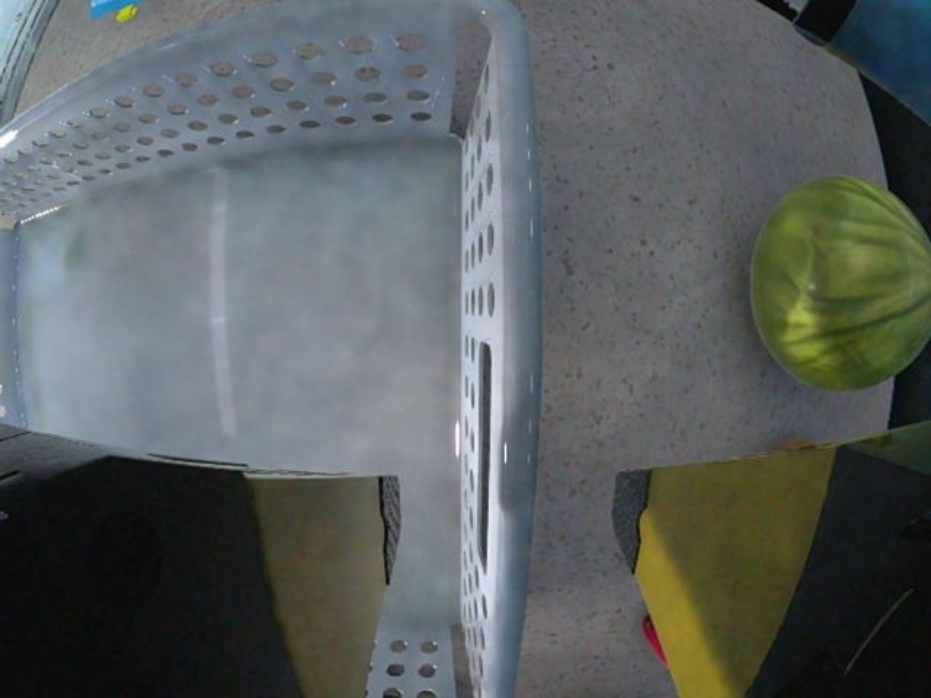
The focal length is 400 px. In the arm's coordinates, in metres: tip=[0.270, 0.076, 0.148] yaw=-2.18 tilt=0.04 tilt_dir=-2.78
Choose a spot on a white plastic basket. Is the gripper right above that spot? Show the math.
White plastic basket: pixel (309, 348)
Going straight down, the gripper lands at: (481, 414)
Offset right in the image ~ -0.072 m
Offset up in the image ~ 0.029 m
Image right, in the arm's axes = (cos(yaw), sin(yaw)) = (cos(-2.18), sin(-2.18)) = (-0.572, -0.820)
Image up, in the arm's axes = (-sin(yaw), cos(yaw)) = (0.820, -0.572)
Move = offset right * image right + offset up * image up = -0.072 * (-0.572, -0.820) + 0.029 * (0.820, -0.572) = (0.065, 0.042) m
Target = tip + move = (0.270, 0.076) + (0.065, 0.042) = (0.335, 0.118) m
Length of the move = sqrt(0.065**2 + 0.042**2) = 0.077 m
Lined up (within 0.02 m)? 0.077 >= 0.02, so no
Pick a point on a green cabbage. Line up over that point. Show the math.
Green cabbage: pixel (869, 294)
Going straight down, the gripper lands at: (481, 414)
Offset right in the image ~ 0.132 m
Offset up in the image ~ 0.053 m
Image right, in the arm's axes = (cos(yaw), sin(yaw)) = (cos(-2.18), sin(-2.18)) = (-0.572, -0.820)
Image up, in the arm's axes = (-sin(yaw), cos(yaw)) = (0.820, -0.572)
Move = offset right * image right + offset up * image up = 0.132 * (-0.572, -0.820) + 0.053 * (0.820, -0.572) = (-0.032, -0.139) m
Target = tip + move = (0.270, 0.076) + (-0.032, -0.139) = (0.238, -0.063) m
Length of the move = sqrt((-0.032)**2 + (-0.139)**2) = 0.143 m
Lined up before moving (within 0.02 m)? 0.143 >= 0.02, so no
